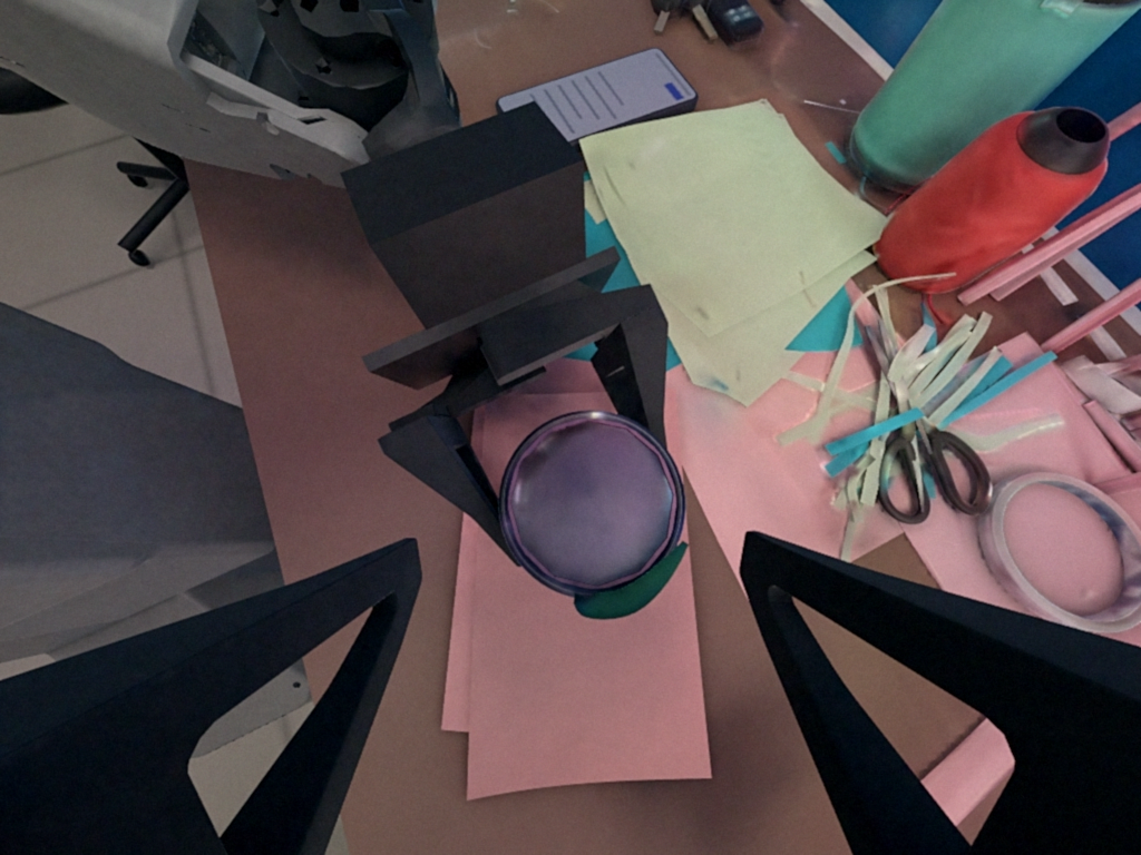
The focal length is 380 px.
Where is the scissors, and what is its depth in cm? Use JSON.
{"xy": [967, 509], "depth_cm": 22.9}
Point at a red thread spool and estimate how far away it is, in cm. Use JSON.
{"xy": [954, 204], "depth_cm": 23.0}
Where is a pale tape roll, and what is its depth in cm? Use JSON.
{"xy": [991, 521], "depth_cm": 22.4}
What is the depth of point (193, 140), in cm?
17.4
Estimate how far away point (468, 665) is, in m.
0.212
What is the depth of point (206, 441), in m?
0.343
